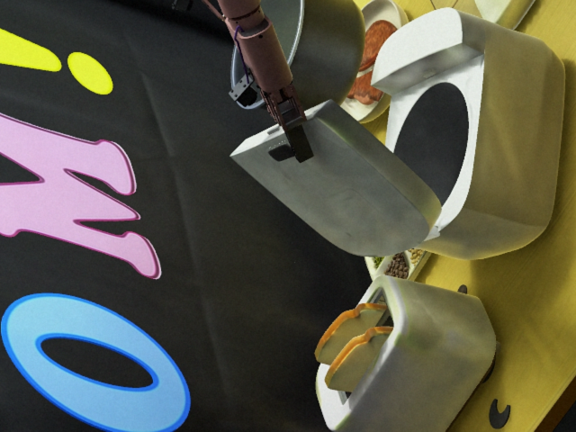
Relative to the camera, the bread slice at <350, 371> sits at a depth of 2.77 metres.
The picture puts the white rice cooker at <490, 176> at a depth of 2.68 metres.
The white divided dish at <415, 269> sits 3.01 metres from the camera.
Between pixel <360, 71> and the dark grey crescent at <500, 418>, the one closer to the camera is the dark grey crescent at <500, 418>.
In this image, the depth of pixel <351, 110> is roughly 3.32 metres.
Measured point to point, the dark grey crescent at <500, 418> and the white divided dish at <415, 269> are 0.33 metres apart.
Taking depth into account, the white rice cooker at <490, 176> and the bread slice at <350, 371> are 0.32 metres apart.
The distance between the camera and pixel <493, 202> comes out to 2.69 metres.
